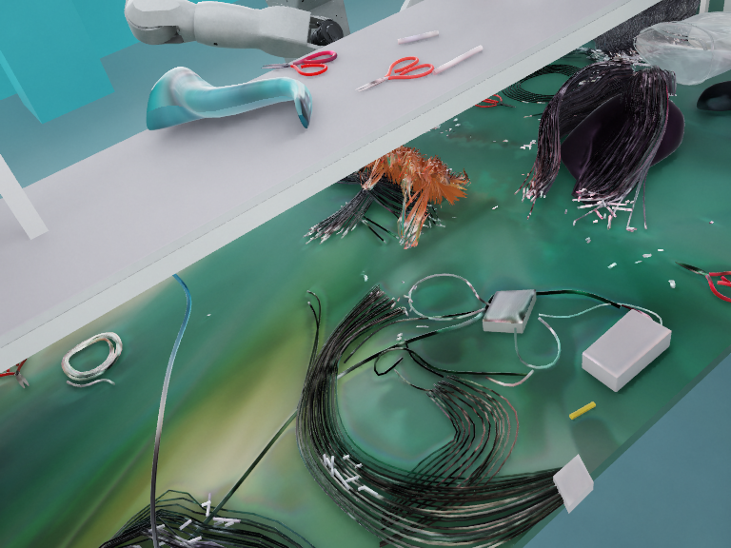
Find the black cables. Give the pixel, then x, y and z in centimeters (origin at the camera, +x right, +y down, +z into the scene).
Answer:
[325, 358], at (-7.8, 16.2, 126.6)

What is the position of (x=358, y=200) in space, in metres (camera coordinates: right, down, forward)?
(-0.018, -0.186, 1.654)

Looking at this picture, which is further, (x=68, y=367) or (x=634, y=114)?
(x=634, y=114)

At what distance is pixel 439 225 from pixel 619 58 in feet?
2.02

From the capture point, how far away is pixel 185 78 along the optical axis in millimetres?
1023

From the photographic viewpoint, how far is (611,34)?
2.09m

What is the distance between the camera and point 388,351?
4.138 ft

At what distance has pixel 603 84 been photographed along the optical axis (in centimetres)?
167.8

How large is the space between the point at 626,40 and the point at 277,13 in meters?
1.10

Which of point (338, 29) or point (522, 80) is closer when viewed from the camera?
point (338, 29)

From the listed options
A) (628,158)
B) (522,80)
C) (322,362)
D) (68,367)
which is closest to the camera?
(322,362)

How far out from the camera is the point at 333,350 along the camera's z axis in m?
1.27

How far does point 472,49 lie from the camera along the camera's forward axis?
1.10m

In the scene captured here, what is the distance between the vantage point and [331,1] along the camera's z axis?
80.16 inches

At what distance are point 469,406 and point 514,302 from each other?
247mm

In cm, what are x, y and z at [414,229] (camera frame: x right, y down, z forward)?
(10.9, -9.9, 146.7)

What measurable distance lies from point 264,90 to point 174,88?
139 millimetres

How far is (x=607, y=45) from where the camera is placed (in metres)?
2.04
